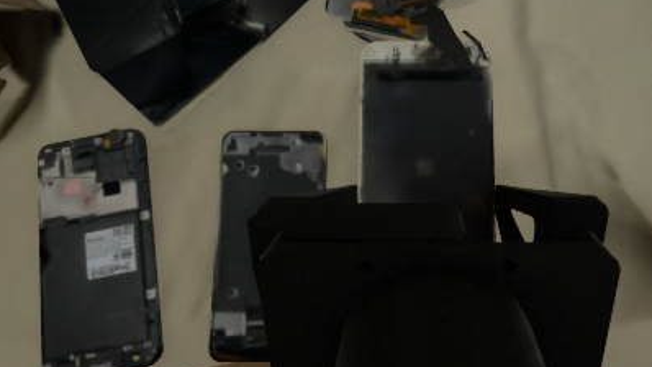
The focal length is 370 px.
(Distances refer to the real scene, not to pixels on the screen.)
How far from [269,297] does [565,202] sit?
0.10 metres

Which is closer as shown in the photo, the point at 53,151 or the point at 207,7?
the point at 207,7

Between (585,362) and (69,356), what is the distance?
29.8 centimetres

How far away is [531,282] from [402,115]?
12.8 centimetres

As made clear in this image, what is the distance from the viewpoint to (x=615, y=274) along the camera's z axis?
0.295 ft

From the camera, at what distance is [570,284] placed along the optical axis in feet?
0.31

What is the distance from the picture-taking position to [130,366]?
11.12 inches

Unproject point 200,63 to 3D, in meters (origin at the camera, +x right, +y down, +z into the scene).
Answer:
(-0.078, -0.085, 0.274)

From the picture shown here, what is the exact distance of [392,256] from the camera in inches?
4.07

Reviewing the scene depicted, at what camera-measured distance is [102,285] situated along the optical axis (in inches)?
11.31

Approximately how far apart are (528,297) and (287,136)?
19.1 cm

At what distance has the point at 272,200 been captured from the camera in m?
0.14

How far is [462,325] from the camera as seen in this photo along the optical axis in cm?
8.3

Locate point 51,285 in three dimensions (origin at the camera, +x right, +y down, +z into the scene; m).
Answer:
(-0.161, 0.060, 0.295)

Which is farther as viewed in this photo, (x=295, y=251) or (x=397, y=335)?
(x=295, y=251)

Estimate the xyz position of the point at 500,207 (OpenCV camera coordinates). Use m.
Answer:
(0.094, 0.012, 0.179)

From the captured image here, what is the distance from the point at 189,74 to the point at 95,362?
0.622 feet

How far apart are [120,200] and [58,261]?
5.3cm

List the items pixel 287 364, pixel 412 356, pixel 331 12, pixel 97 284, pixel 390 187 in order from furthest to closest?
pixel 97 284
pixel 331 12
pixel 390 187
pixel 287 364
pixel 412 356

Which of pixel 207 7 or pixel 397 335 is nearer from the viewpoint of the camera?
pixel 397 335

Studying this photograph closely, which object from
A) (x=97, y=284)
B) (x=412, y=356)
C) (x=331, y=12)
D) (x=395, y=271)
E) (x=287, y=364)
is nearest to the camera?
(x=412, y=356)

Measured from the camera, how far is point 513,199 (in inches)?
6.17

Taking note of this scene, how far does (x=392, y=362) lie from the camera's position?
8.0 centimetres
